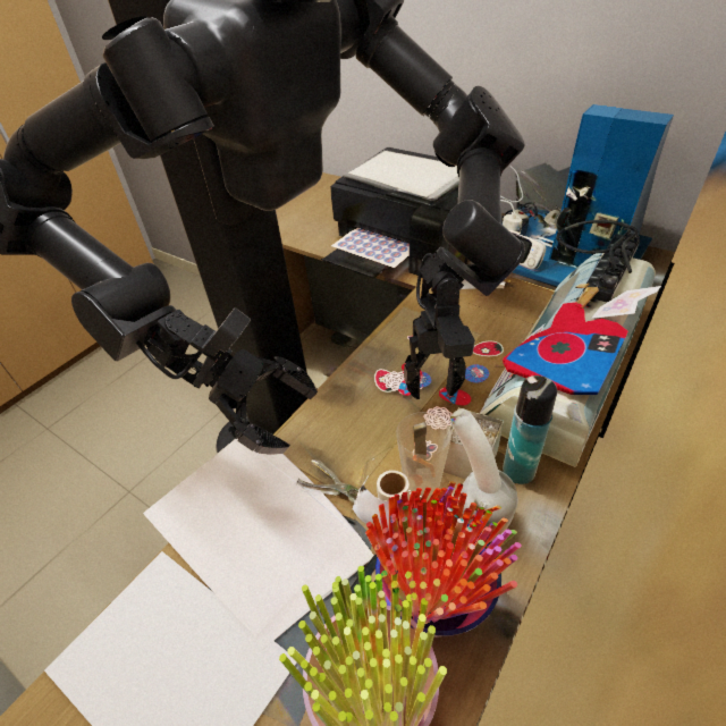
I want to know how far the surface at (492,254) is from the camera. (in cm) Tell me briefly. I'd estimate 80.0 centimeters.
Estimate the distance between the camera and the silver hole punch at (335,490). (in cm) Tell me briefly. Depth: 89.1 centimeters.
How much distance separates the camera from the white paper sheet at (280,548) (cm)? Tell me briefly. Somewhere near 82.3 centimeters.
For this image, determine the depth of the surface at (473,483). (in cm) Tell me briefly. 77.8 centimeters.
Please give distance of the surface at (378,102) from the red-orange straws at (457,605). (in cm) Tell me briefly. Looks like 151.7 centimeters.
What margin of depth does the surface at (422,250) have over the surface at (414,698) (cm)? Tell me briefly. That's about 76.7 centimeters.
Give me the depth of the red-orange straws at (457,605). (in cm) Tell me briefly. It's 58.2 centimeters away.
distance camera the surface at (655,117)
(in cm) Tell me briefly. Around 103.9 centimeters.
